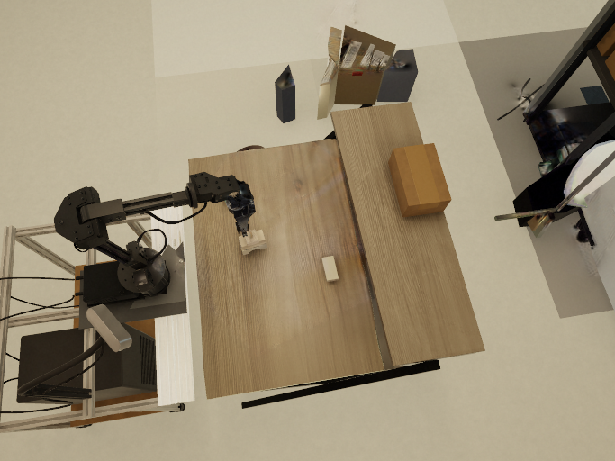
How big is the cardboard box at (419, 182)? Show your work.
Actual size ≈ 16.1 cm
Opposite edges: (410, 145), (428, 214)
Apparent size = √((428 − 410)² + (214 − 145)²) = 71 px
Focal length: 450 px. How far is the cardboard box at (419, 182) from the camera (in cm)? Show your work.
Depth = focal length × actual size ÷ apparent size = 450 × 16.1 ÷ 71 = 102.0 cm
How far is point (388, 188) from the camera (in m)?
1.065
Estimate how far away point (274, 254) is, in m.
1.140
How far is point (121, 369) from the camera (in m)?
1.098
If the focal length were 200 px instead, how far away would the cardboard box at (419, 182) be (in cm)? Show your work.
Depth = focal length × actual size ÷ apparent size = 200 × 16.1 ÷ 71 = 45.4 cm
